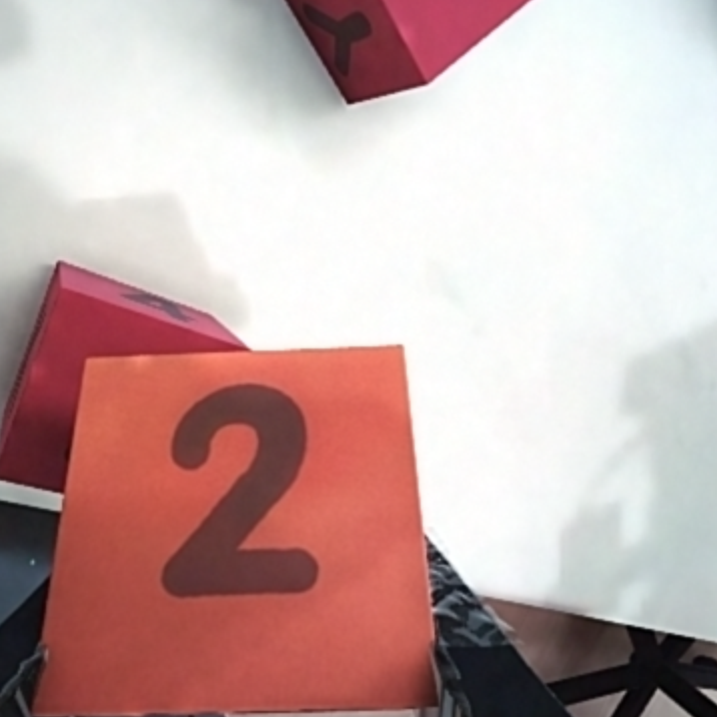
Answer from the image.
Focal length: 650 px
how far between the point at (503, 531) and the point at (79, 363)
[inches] 8
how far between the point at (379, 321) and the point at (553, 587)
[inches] 7
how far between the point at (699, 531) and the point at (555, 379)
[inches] 6
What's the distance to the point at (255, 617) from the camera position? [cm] 8
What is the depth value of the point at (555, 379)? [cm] 28
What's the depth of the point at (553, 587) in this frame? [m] 0.31
